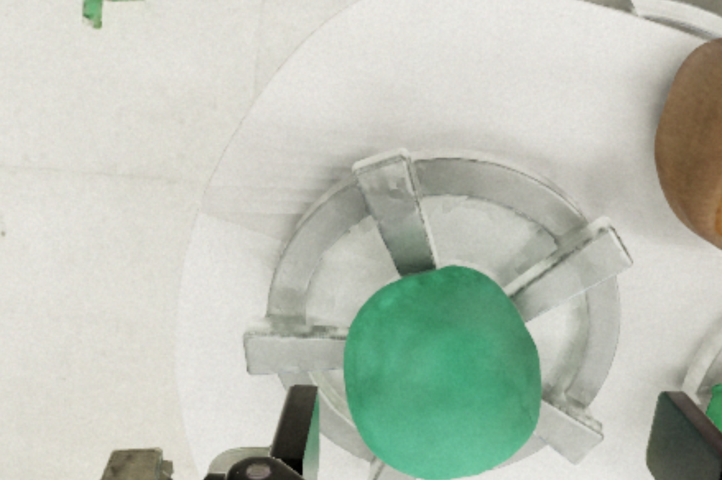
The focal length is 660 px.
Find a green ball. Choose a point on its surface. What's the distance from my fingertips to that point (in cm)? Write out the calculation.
Where the fingertips would meet: at (482, 401), depth: about 17.1 cm
Green ball: at (411, 339), depth: about 18.0 cm
Ahead = object depth - fingertip depth = 18.0 - 17.1 = 0.9 cm
Right of the fingertips: about -1.8 cm
Down from the fingertips: about -1.6 cm
Distance = sqrt(ahead^2 + right^2 + down^2) = sqrt(0.9^2 + (-1.8)^2 + (-1.6)^2) = 2.6 cm
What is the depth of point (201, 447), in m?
0.286
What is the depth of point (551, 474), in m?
0.276
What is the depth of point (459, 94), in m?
0.207
